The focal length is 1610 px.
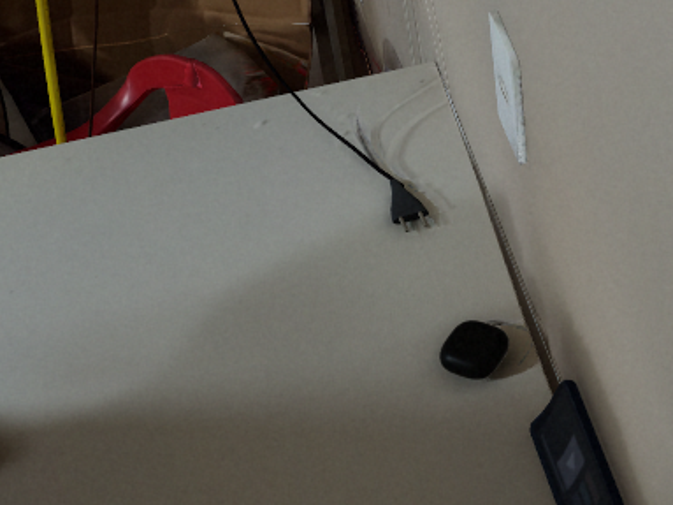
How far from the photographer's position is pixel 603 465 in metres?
1.223

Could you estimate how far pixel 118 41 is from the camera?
273.7 centimetres

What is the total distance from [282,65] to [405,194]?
1.174m

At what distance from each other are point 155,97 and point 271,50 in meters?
0.286

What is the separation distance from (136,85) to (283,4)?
1.696 feet

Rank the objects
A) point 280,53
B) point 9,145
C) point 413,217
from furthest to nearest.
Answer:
point 280,53 > point 9,145 > point 413,217

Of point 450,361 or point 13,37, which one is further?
point 13,37

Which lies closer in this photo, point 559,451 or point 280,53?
point 559,451

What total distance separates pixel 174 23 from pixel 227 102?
29.41 inches

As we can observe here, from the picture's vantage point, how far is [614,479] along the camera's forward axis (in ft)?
3.989

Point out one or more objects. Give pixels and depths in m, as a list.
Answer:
- black power cord [403, 206]: 1.554 m
- yellow pole [55, 97]: 1.720 m
- small black gadget [484, 356]: 1.373 m

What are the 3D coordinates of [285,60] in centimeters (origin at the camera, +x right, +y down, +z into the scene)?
(-8.5, -32.0, 269.0)

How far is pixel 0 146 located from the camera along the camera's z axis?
98.78 inches

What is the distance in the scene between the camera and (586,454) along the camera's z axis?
4.088ft

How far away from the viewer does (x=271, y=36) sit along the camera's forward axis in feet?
8.727

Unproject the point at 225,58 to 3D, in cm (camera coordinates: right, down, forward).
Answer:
(-17.4, -30.5, 254.5)

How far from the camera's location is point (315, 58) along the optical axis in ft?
8.524

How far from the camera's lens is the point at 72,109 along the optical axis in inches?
98.62
